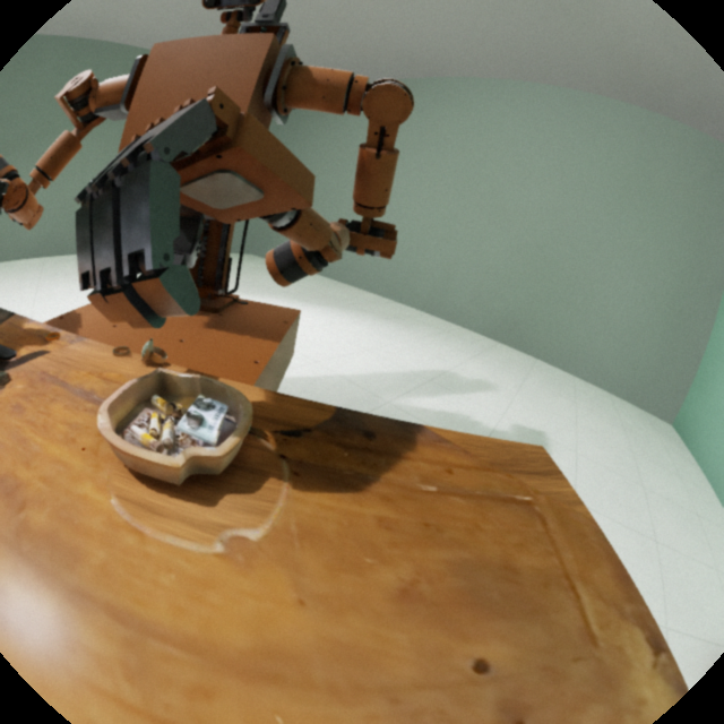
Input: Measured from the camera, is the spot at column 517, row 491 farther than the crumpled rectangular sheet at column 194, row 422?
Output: Yes.
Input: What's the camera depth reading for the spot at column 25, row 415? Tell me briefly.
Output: About 15.4 centimetres from the camera.
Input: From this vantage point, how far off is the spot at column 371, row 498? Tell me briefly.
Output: Roughly 20.7 centimetres.
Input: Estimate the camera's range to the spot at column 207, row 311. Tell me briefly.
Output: Somewhere near 78.5 centimetres.
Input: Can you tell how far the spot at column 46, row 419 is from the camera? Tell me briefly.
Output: Roughly 16.4 centimetres from the viewpoint.
